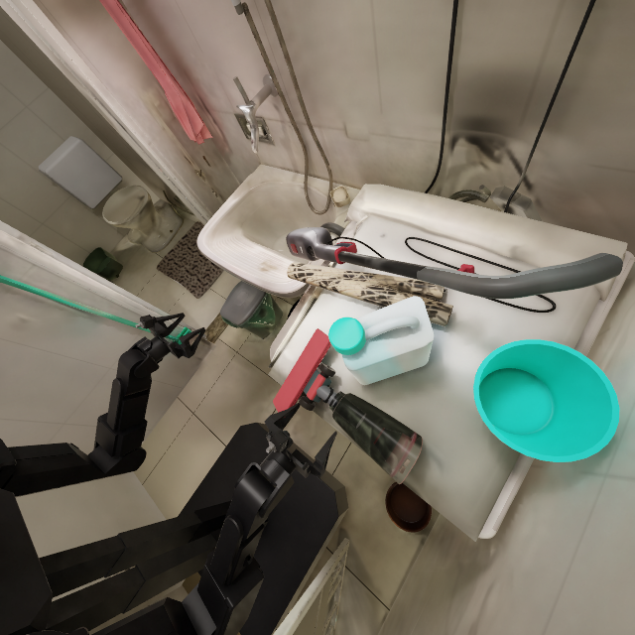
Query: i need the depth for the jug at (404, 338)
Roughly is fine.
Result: 48cm
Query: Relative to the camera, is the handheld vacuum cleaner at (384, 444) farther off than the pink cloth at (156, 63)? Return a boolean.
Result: false
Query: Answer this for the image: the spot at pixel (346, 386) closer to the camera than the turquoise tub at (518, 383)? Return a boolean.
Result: false
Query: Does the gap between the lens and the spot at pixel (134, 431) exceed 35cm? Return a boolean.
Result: true
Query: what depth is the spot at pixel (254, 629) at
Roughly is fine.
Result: 105cm
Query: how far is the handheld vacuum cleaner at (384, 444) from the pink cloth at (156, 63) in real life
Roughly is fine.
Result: 128cm
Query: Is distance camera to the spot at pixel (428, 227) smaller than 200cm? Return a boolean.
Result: true
